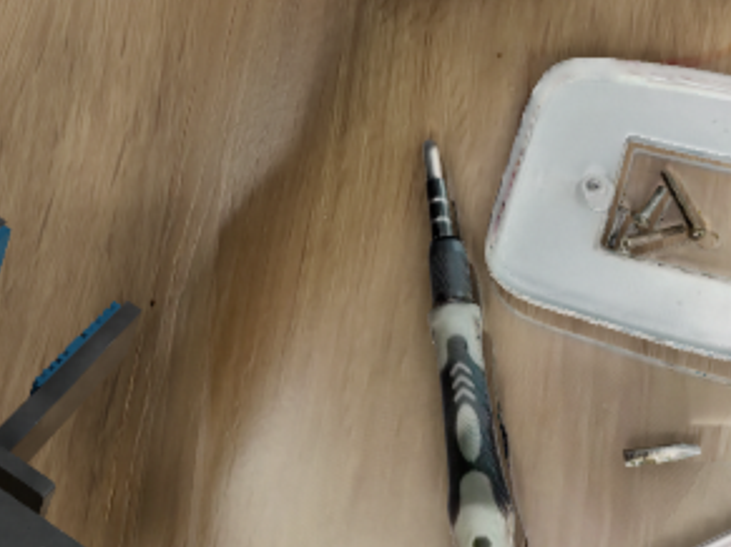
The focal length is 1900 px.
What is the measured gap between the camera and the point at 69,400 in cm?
57.1

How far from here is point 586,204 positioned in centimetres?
62.8

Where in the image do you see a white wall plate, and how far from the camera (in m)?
(689, 312), 0.610 m

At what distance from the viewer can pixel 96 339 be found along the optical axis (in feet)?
1.90

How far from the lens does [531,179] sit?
0.64 m

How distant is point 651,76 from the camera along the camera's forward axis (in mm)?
637

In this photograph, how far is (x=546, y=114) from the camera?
64.1 centimetres
